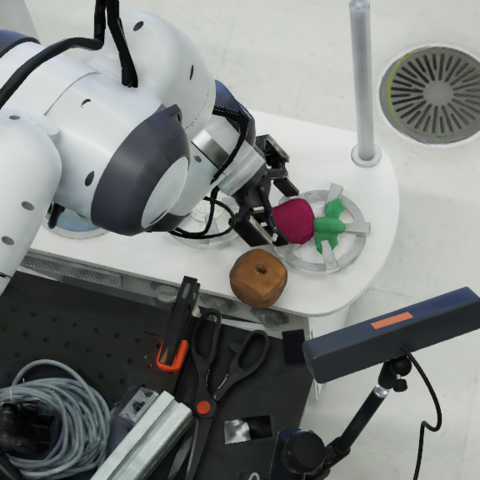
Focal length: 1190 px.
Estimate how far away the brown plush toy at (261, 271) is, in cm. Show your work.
Real span ≈ 7.7 cm
Opposite edges: (243, 302), (272, 254)
Apparent span = √((272 − 243)² + (302 − 254)²) = 56 px
Distance from the camera = focal length × real span / apparent span = 1190 × 7.7 / 56 = 163.6 cm
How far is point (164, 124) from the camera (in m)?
0.963
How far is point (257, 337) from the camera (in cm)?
135.1
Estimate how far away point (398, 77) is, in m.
2.343
